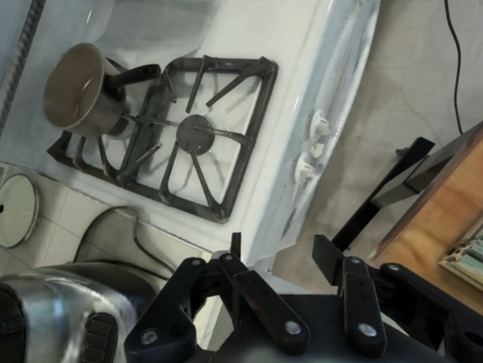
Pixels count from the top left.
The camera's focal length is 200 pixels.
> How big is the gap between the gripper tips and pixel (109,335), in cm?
About 25.3 centimetres.
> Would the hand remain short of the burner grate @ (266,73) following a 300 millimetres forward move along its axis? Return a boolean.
False
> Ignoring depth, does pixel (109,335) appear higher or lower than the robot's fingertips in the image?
Pixel (109,335) is lower in the image.
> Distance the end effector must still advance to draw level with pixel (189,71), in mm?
It's 280 millimetres.
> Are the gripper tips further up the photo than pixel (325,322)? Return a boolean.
True.
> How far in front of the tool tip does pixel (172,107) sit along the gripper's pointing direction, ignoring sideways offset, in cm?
I'd say 30.2 centimetres.
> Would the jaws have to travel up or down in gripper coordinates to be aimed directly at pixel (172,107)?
Go up.
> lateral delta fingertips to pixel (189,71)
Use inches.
4.8 inches to the left, approximately.
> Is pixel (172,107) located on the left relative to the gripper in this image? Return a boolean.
True
